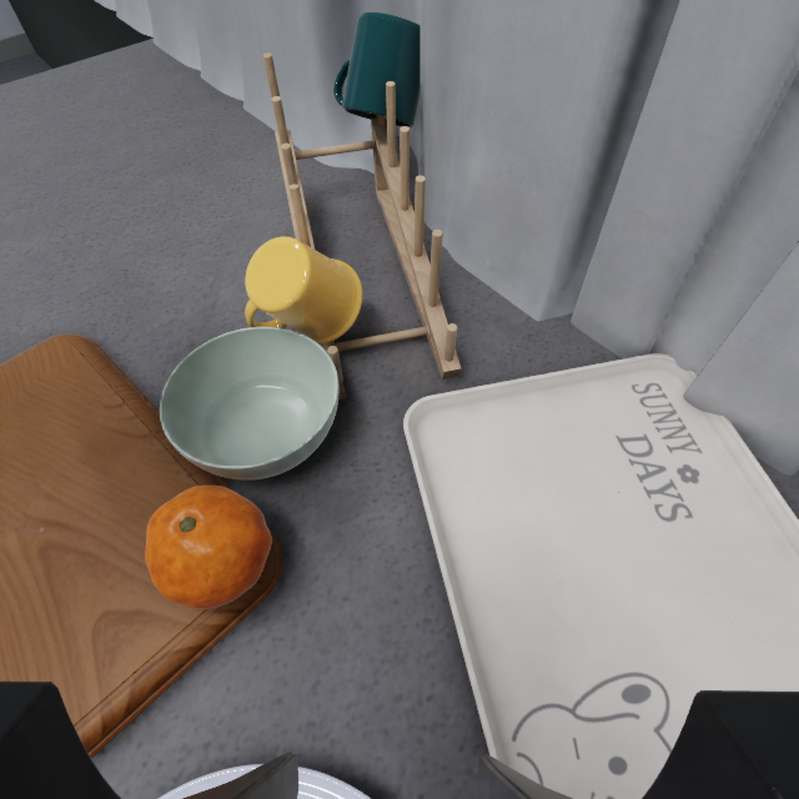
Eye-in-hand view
### Determine whether the orange or the wooden dish rack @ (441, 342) is closer to the gripper's fingertip. Tell me briefly.
Nearer: the orange

### How far are you from the green bowl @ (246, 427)? Measure from the fingertips. Tell me briefly.
Close to 35.9 cm.

### Would a 20 cm advance of the TCP along its approach vector fall short of the yellow mug @ (311, 305)?
Yes

